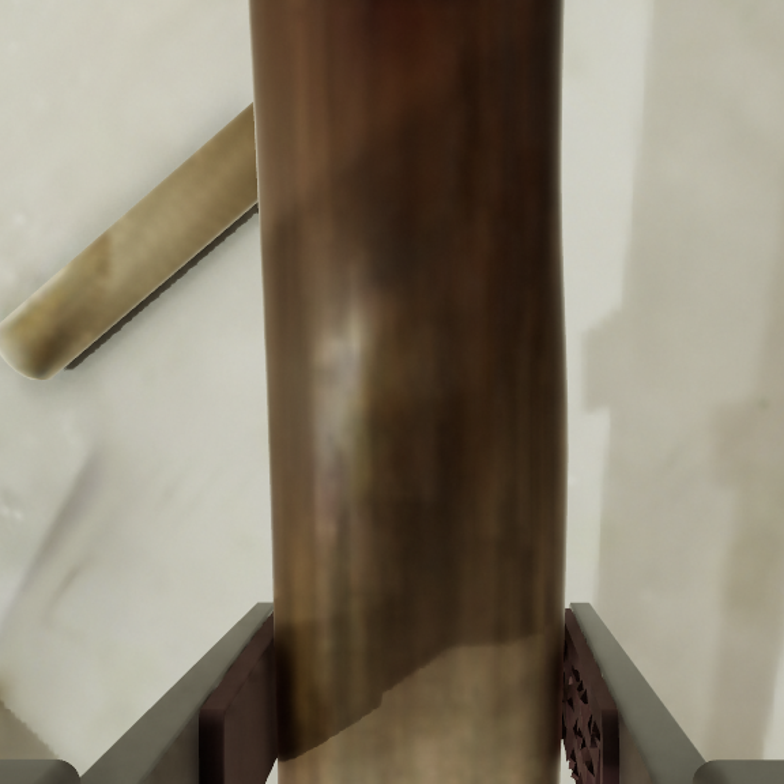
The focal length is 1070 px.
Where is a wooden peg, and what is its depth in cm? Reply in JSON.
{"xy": [33, 328], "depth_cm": 28.7}
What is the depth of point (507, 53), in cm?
13.4
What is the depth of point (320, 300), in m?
0.140
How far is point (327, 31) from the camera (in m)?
0.133
